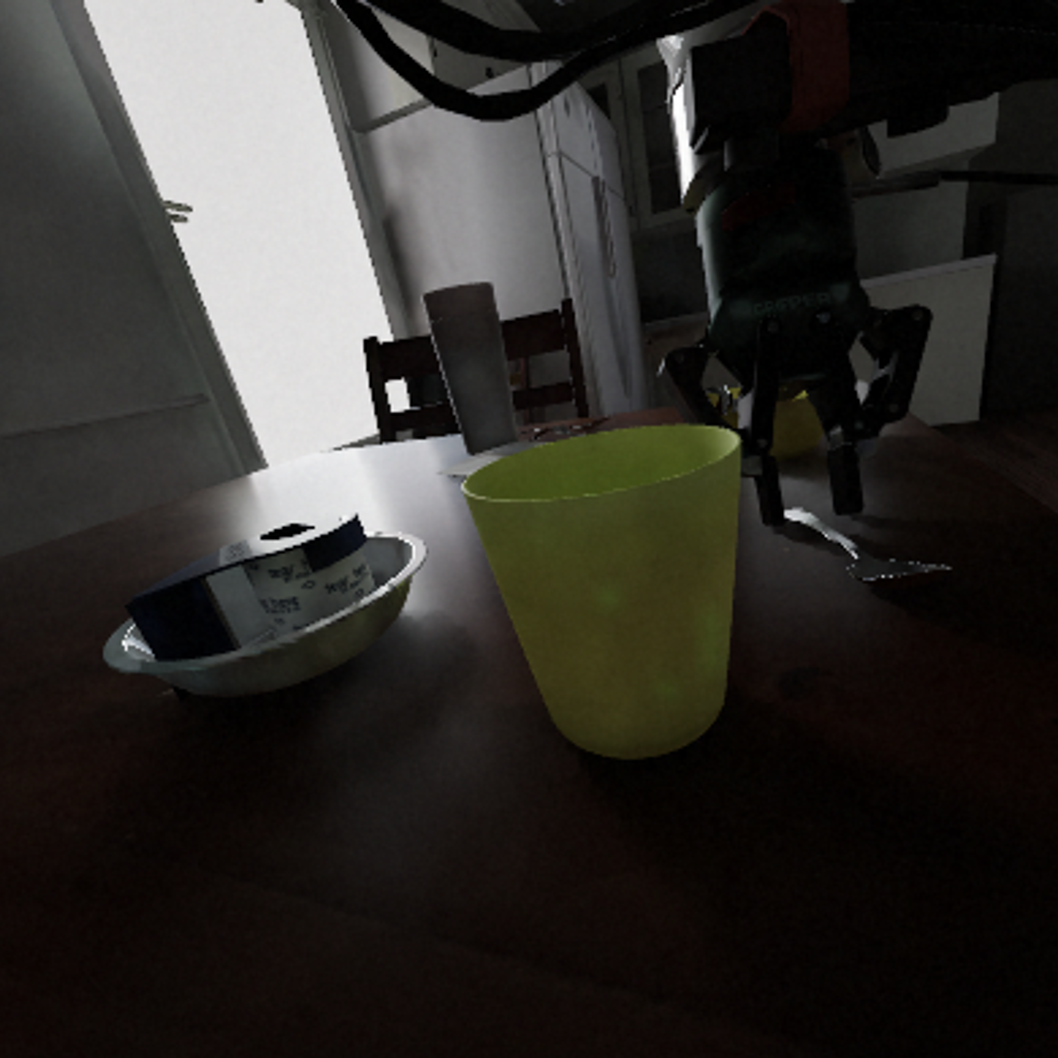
**Would a 4 cm slot accommodate the yellow cup at column 617, row 538 widthwise?**
No.

**Please report the distance between the lens and the yellow cup at column 617, row 538. Report lengths in centimeters.**
It's about 11.3 cm away.

**real length of the yellow cup at column 617, row 538? Report lengths in centimeters.**
It measures roughly 10.3 cm.

